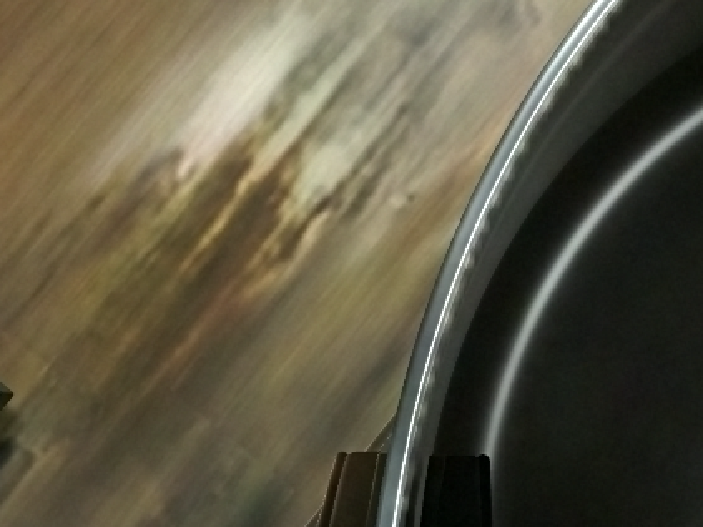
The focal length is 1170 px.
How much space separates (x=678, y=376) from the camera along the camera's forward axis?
18.9 centimetres

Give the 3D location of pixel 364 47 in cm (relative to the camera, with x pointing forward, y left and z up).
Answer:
(113.6, -1.4, 21.0)

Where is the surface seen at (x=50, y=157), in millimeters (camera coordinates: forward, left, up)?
(1153, 285, 102)

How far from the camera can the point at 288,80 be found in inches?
44.85

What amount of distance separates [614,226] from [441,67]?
0.949m

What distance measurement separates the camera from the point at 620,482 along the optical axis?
7.38 inches

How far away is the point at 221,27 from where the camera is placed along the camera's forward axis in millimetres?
1155

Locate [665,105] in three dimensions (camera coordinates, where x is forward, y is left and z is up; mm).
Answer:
(193, -53, 27)

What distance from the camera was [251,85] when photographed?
114.2 centimetres

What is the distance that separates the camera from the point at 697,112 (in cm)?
19.5

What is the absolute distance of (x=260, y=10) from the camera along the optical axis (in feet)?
3.784

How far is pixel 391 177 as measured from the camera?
3.653 feet

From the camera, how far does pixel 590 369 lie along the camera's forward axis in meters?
0.191
